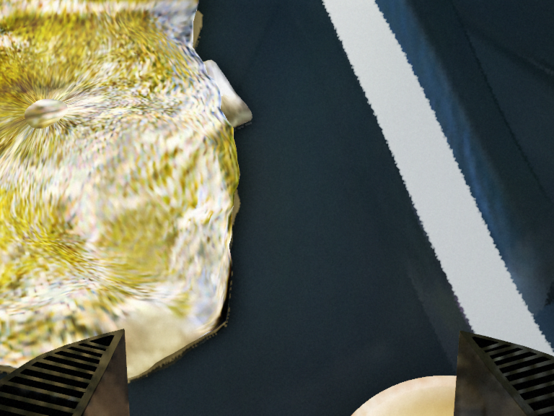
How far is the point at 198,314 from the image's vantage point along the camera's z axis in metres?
0.337

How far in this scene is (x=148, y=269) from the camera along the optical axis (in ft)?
1.118

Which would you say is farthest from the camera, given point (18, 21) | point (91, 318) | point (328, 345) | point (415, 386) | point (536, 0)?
point (536, 0)

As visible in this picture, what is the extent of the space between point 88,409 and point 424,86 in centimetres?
32.9

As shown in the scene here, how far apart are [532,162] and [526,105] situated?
0.036 metres

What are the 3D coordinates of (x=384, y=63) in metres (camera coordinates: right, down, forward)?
(0.060, -0.080, 0.427)

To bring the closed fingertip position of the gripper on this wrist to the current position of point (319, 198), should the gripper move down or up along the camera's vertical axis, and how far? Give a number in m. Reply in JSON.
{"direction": "up", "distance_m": 0.040}

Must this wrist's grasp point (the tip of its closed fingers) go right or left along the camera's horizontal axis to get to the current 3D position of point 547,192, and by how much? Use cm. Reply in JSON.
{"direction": "right", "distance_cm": 13.3}

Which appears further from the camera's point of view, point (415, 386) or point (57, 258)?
point (57, 258)

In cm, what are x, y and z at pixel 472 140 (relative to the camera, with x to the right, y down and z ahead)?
(10.2, -3.5, 40.3)

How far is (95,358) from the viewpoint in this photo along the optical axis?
142 mm

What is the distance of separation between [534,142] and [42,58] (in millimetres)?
265

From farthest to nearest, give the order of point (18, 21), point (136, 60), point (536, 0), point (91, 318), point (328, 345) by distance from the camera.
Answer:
point (536, 0) > point (18, 21) > point (136, 60) > point (328, 345) > point (91, 318)

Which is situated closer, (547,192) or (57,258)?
(57,258)

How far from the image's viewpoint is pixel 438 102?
41.5cm

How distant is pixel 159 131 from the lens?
14.52 inches

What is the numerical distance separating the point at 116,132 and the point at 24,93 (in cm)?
7.0

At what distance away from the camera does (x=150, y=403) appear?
33.3 cm

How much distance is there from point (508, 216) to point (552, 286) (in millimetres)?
40

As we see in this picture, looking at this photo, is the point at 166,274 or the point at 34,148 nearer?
the point at 166,274

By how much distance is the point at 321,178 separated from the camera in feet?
1.280

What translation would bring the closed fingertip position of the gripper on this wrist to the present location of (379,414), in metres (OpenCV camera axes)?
(0.033, 0.037, 0.100)

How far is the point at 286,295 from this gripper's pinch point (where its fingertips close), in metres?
0.189

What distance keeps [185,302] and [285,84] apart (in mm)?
143

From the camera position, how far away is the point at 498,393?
13.8 cm

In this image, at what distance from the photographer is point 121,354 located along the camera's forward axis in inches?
5.98

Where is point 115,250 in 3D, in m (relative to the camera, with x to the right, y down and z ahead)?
(-0.072, 0.019, 0.341)
